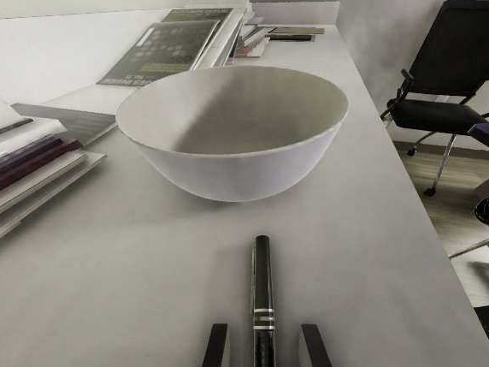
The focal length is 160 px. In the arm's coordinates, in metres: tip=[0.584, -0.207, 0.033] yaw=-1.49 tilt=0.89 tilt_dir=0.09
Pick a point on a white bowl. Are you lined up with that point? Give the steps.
White bowl: pixel (247, 135)
Spot straight below the gripper: (264, 338)
Offset right in the picture ≈ -0.017 m
Offset up in the picture ≈ 0.196 m
Picture right, in the arm's axes = (cos(yaw), sin(yaw)) = (cos(-1.49), sin(-1.49)) = (0.081, -0.997)
Picture up, in the arm's axes = (-sin(yaw), cos(yaw)) = (0.997, 0.081)
Move = offset right × picture right + offset up × picture up = -0.017 × (0.081, -0.997) + 0.196 × (0.997, 0.081) = (0.194, 0.033) m
Goal = tip + move = (0.584, -0.207) + (0.194, 0.033) = (0.778, -0.174) m
Length of the move = √(0.194² + 0.033²) = 0.197 m
Lined up (within 0.02 m)? 0.197 ≥ 0.02, so no
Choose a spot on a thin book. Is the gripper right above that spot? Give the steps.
Thin book: pixel (12, 141)
Spot straight below the gripper: (264, 338)
Offset right in the picture ≈ -0.213 m
Offset up in the picture ≈ 0.130 m
Picture right, in the arm's axes = (cos(yaw), sin(yaw)) = (cos(-1.49), sin(-1.49)) = (0.081, -0.997)
Picture up, in the arm's axes = (-sin(yaw), cos(yaw)) = (0.997, 0.081)
Move = offset right × picture right + offset up × picture up = -0.213 × (0.081, -0.997) + 0.130 × (0.997, 0.081) = (0.112, 0.223) m
Goal = tip + move = (0.584, -0.207) + (0.112, 0.223) = (0.696, 0.016) m
Length of the move = √(0.112² + 0.223²) = 0.250 m
Lined up (within 0.02 m)? 0.250 ≥ 0.02, so no
